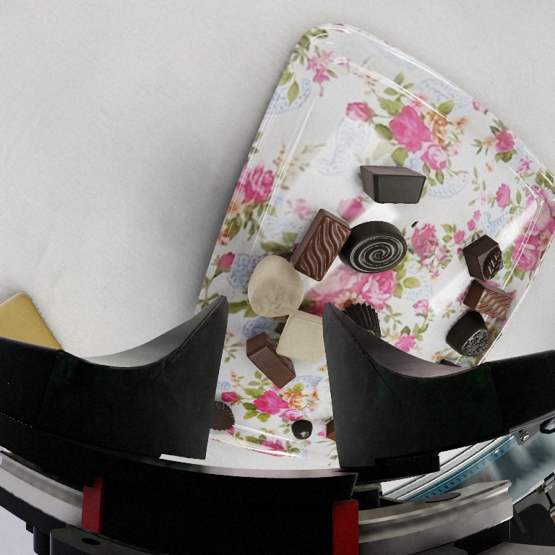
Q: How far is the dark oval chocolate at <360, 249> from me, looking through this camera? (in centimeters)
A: about 14.2 centimetres
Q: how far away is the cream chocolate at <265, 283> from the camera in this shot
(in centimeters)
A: about 14.4 centimetres
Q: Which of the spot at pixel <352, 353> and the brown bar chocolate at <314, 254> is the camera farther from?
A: the brown bar chocolate at <314, 254>
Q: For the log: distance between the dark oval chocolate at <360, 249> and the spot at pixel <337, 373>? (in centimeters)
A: about 6.4 centimetres
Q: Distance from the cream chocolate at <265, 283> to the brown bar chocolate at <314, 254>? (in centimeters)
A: about 2.9 centimetres
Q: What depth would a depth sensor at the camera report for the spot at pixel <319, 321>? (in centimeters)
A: about 16.1 centimetres
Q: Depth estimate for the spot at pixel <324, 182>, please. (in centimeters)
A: about 14.4 centimetres
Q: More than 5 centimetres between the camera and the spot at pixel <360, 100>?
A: yep
